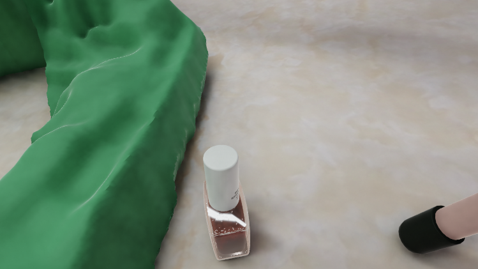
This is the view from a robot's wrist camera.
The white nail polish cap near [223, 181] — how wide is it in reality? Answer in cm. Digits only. 1.5
